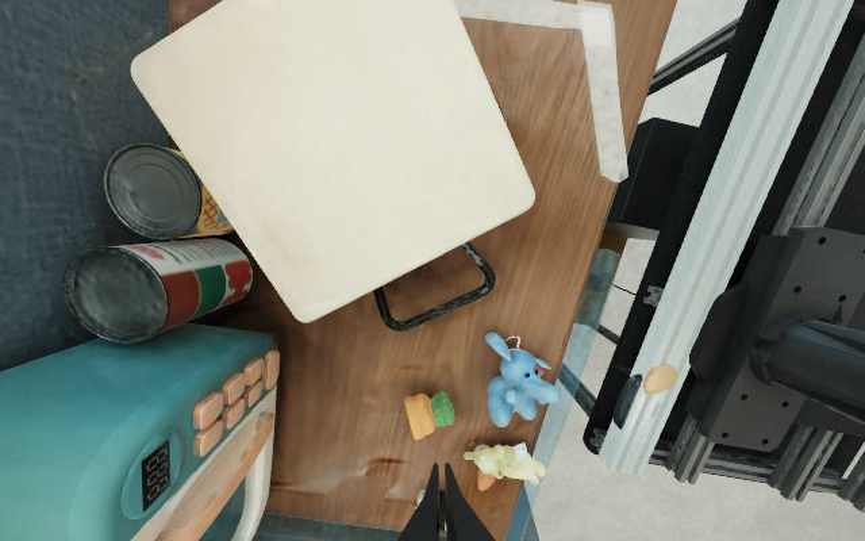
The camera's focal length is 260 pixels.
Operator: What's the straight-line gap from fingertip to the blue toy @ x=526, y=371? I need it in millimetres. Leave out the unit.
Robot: 114
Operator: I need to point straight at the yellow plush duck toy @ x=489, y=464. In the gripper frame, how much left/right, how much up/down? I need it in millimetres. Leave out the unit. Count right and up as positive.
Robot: [52, -59]
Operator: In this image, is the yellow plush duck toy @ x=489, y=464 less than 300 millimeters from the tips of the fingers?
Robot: yep
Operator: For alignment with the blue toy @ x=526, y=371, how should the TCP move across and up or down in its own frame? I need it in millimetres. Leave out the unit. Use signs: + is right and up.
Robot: [79, 42]
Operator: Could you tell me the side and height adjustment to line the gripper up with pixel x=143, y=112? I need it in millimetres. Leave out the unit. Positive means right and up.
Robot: [-228, 247]
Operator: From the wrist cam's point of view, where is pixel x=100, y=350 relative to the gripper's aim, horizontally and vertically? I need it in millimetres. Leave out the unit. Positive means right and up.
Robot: [-229, 69]
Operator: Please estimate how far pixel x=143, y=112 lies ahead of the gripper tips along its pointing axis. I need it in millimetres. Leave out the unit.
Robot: 10
